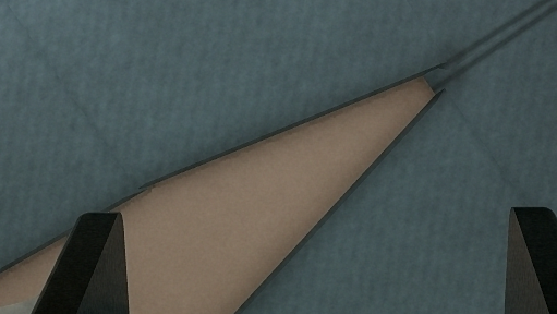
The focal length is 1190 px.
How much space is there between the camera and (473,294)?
0.291 meters

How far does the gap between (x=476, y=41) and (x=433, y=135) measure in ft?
0.081

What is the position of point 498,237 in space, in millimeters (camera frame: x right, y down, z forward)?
(53, 19, 287)

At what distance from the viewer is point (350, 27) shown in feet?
0.929

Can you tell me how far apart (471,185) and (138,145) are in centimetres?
8.2

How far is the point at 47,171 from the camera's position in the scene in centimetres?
29.9

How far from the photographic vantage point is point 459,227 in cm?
28.8

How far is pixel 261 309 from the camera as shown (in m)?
0.298

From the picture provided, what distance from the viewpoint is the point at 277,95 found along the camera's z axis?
11.35 inches

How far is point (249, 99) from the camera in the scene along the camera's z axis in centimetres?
28.9

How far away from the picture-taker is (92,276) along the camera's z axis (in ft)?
0.514

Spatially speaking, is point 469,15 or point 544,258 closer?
point 544,258

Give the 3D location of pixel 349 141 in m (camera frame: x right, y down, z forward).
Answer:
(0.017, -0.004, 0.293)

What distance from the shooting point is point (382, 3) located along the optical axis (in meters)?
0.281

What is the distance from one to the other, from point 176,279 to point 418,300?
61mm

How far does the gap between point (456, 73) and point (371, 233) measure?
44 millimetres

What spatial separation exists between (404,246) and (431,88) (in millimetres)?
39

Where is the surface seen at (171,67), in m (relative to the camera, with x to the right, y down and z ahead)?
(-0.026, -0.022, 0.290)

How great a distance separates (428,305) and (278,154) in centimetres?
5.2
